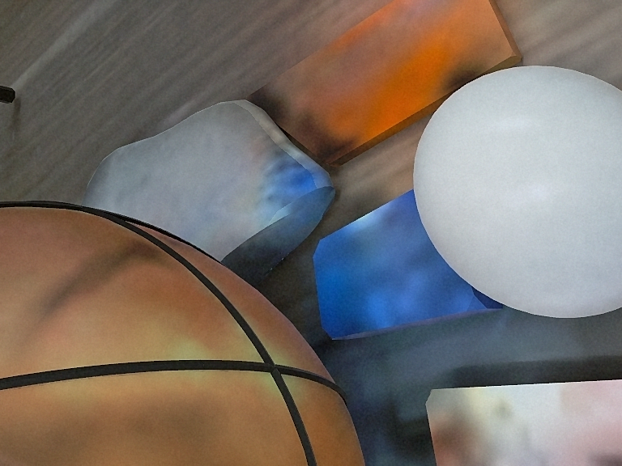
* **extra depth of pixel <466, 4> over the white egg seen at <508, 192> (inches):** 2.2
* **pixel <229, 174> z-depth (inches):** 8.9
* **pixel <428, 442> depth value (inches):** 7.4
* **pixel <562, 288> camera depth (inches):** 5.5
* **camera depth of pixel <577, 348> (inches):** 6.5
* **pixel <533, 194> depth (inches):** 5.2
* **camera depth of pixel <153, 154> (inches):** 10.0
